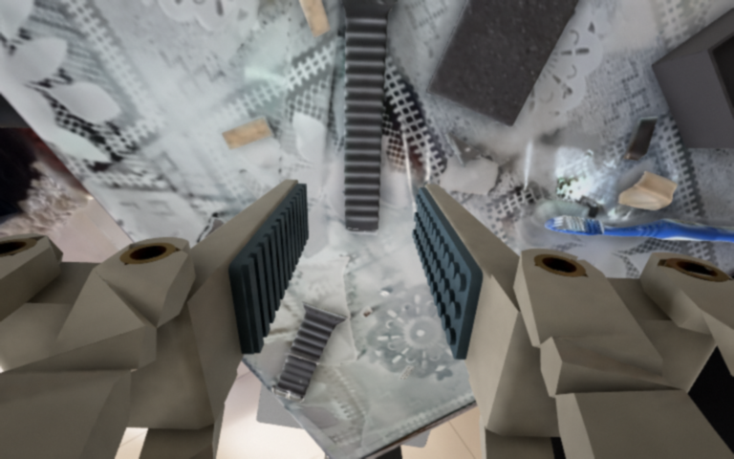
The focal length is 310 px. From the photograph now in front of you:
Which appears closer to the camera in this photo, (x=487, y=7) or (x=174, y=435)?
(x=174, y=435)

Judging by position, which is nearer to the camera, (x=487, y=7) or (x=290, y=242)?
(x=290, y=242)

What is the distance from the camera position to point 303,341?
23.1 centimetres

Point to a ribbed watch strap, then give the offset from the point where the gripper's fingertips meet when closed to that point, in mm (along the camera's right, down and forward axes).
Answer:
(302, 368), offset (-48, 112, 134)

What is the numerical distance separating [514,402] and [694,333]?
0.94 inches

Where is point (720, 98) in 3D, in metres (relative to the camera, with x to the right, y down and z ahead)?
(0.188, -0.070, 0.165)

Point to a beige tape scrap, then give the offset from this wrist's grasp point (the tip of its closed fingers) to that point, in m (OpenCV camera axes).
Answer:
(660, 192), offset (0.190, -0.018, 0.094)

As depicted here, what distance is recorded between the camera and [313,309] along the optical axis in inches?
8.78

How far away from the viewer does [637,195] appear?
0.667 feet

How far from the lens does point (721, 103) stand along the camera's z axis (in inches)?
6.52

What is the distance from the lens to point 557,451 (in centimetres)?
42.6

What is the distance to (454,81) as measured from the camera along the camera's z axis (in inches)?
7.29

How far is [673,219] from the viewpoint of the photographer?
8.06 inches

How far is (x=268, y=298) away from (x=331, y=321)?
0.567 ft

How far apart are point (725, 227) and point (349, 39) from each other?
10.77 inches

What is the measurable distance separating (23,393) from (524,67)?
22.7 centimetres

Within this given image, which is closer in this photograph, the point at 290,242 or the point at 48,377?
the point at 48,377

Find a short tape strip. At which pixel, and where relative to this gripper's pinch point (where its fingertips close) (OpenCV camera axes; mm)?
(240, 134), offset (-78, -54, 91)

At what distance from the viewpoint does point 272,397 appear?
33.50 inches

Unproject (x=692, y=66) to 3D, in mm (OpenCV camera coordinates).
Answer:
(176, -88, 167)
